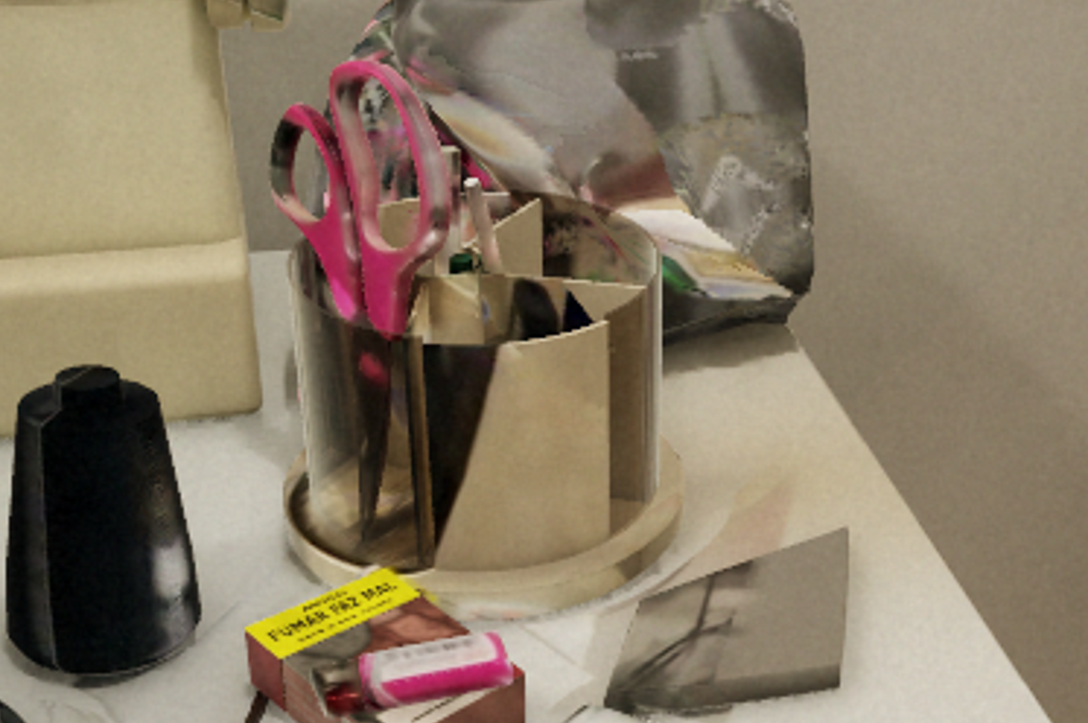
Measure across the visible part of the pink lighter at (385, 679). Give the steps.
True size ≈ 6.6 cm
Opposite edges: (315, 694), (507, 656)
Size in pixels = sqrt((507 - 315)^2 + (694 - 656)^2) = 196 px
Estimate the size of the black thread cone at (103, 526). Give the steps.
True size ≈ 11.2 cm
Opposite edges: (103, 368), (103, 672)
Size in pixels = 672 - 368 = 304 px
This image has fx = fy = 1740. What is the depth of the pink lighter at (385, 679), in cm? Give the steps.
Depth = focal length * true size / size in pixels = 1740 * 6.6 / 196 = 58.6 cm
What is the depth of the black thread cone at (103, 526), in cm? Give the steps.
Depth = focal length * true size / size in pixels = 1740 * 11.2 / 304 = 64.1 cm
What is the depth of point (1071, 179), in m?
1.112
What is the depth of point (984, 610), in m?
1.278
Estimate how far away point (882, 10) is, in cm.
101.7
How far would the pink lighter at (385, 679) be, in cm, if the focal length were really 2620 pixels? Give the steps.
Depth = focal length * true size / size in pixels = 2620 * 6.6 / 196 = 88.2 cm
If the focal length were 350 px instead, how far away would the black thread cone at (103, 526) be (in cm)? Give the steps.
Depth = focal length * true size / size in pixels = 350 * 11.2 / 304 = 12.9 cm
